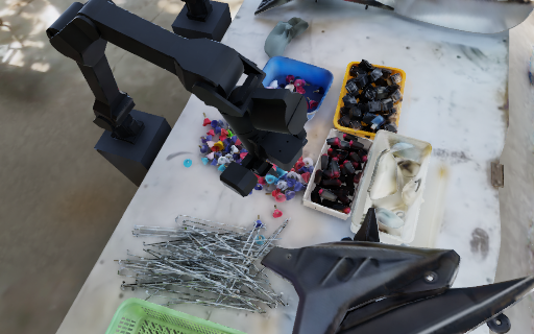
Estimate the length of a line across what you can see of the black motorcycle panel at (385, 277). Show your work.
True size ≈ 26.7 cm
Opposite edges: (296, 291), (459, 267)
Apparent size = √((459 - 296)² + (291 - 267)²) = 165 px
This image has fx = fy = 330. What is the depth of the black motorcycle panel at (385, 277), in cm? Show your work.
Distance from the camera = focal length · true size / apparent size = 330 · 26.7 / 165 = 53.4 cm
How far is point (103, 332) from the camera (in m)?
0.650
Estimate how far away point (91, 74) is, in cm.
58.8
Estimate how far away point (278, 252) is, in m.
0.637
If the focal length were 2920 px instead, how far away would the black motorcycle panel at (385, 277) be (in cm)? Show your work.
Distance from the camera = focal length · true size / apparent size = 2920 · 26.7 / 165 = 472.5 cm
